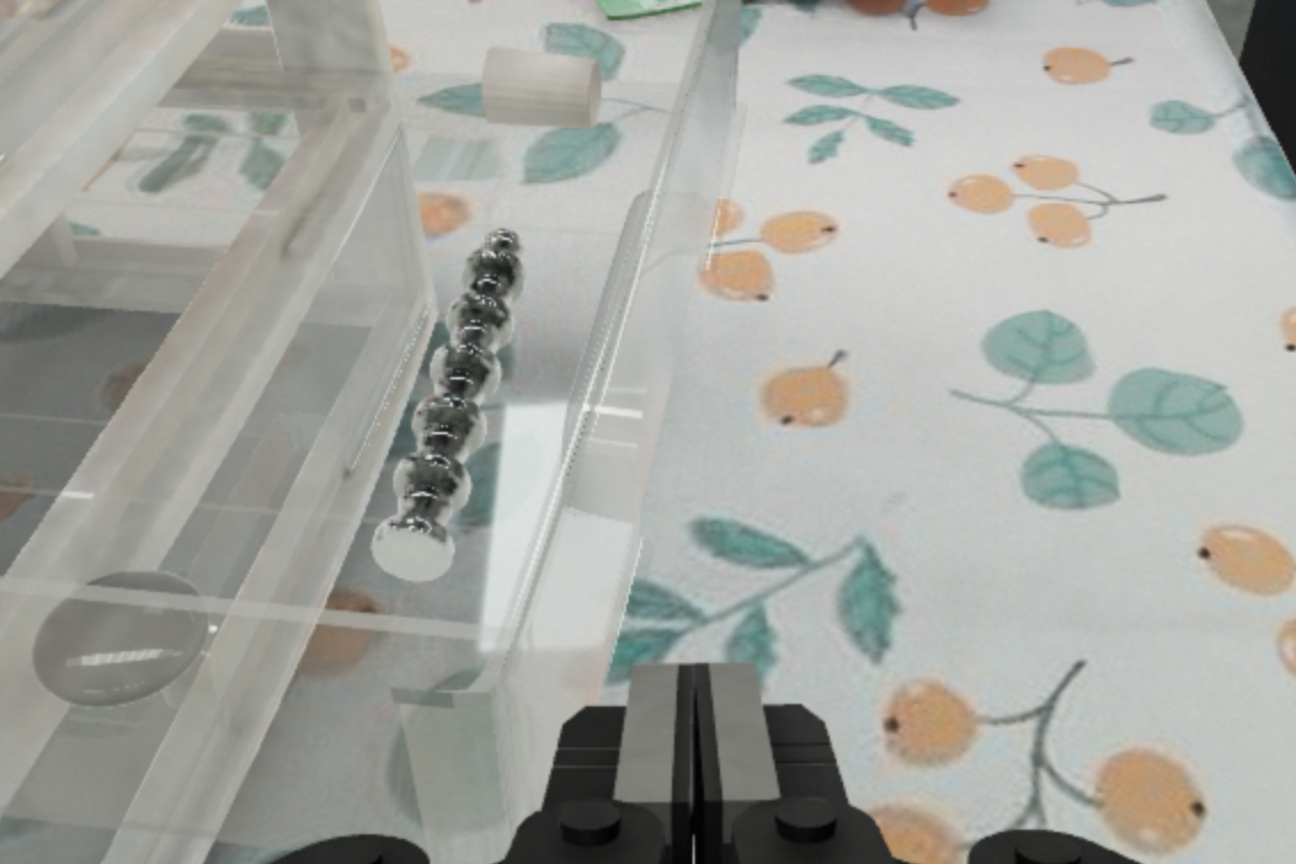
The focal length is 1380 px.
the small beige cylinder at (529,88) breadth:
1.5 cm.
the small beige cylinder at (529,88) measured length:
2.5 cm.
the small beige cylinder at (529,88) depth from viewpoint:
28.9 cm.
